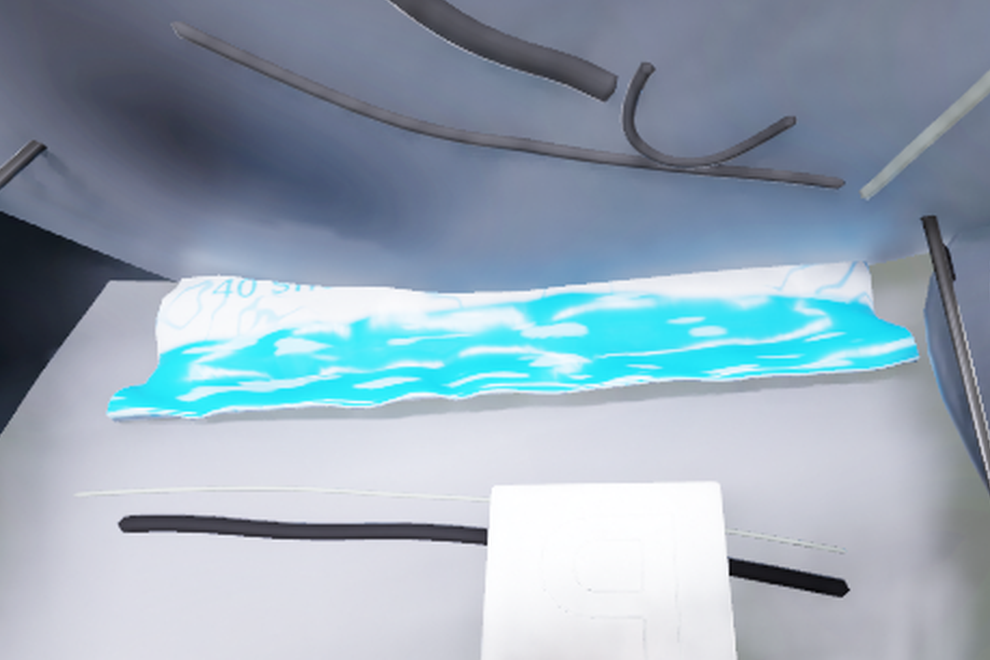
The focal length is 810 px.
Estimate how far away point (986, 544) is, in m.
0.215
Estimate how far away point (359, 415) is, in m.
0.243
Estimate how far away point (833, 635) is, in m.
0.211
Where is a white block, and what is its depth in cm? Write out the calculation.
Pixel: (594, 617)
Endpoints: (483, 623), (732, 620)
Apparent span = √((732 − 483)² + (623 − 620)²) = 249 px
True span ≈ 5.2 cm
Depth = focal length × true span / apparent span = 810 × 5.2 / 249 = 16.9 cm
